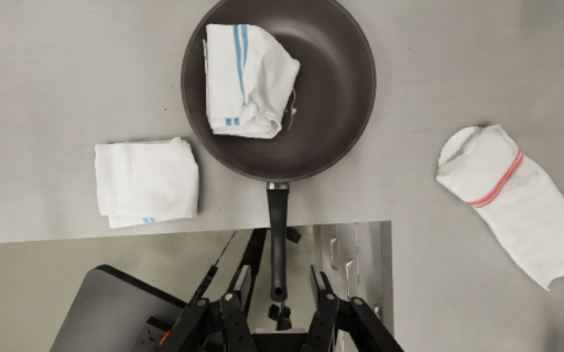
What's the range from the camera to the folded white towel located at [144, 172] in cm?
30.3
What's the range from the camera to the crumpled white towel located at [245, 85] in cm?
23.2
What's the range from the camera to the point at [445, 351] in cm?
34.7
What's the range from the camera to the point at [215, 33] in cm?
24.6
